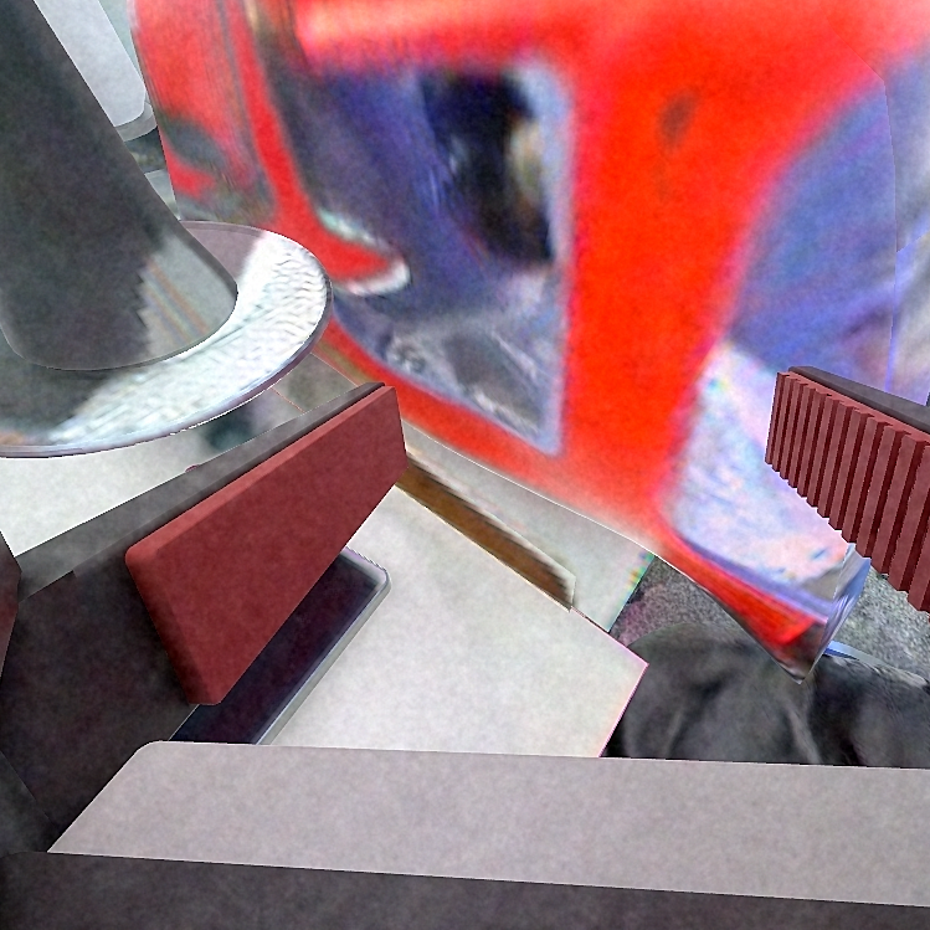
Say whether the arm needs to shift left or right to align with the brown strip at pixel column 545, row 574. Left.
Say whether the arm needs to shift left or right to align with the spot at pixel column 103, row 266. Left.
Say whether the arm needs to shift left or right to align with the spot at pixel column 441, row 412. Left.
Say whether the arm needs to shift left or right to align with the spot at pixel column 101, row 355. Left.
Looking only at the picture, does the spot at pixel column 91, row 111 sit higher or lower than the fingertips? Higher.
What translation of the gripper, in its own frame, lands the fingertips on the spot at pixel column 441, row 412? 93 mm left, 64 mm down, 197 mm forward.
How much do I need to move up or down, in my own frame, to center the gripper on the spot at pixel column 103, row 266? 35 mm up.
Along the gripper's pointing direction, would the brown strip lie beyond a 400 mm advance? No.
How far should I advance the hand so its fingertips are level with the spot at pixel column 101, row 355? Roughly 6 mm.
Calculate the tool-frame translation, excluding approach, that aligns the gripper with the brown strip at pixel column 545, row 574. 13 mm left, 167 mm down.
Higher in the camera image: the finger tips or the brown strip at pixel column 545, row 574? The finger tips.
